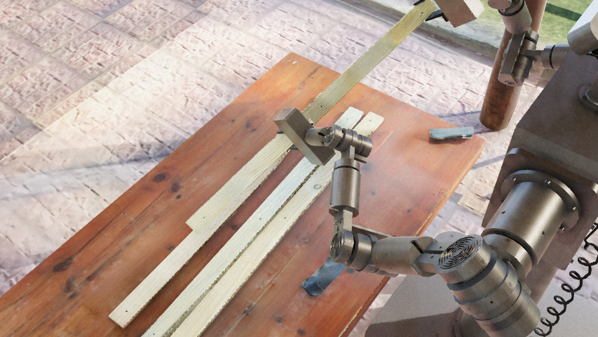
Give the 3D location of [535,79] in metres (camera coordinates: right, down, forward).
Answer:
(1.235, -0.462, 2.995)

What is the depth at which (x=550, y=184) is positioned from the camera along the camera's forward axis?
0.918 meters

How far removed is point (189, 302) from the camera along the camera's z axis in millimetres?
1398

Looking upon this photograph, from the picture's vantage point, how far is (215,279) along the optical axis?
143.6 centimetres

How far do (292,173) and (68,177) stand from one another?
1.480 m

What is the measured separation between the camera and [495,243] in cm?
87.0

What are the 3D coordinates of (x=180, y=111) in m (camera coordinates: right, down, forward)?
(-0.607, -0.293, 2.939)

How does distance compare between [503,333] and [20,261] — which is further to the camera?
[20,261]

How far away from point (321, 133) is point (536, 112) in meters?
0.466

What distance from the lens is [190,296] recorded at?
4.619ft

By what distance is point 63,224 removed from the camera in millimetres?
2511

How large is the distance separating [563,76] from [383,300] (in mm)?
1387

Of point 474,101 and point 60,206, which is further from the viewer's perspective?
point 474,101

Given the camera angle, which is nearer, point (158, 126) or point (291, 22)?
point (158, 126)

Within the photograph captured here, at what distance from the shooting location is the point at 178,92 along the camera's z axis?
3031mm

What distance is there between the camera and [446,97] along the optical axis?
293.5cm

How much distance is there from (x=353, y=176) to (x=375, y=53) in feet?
1.625
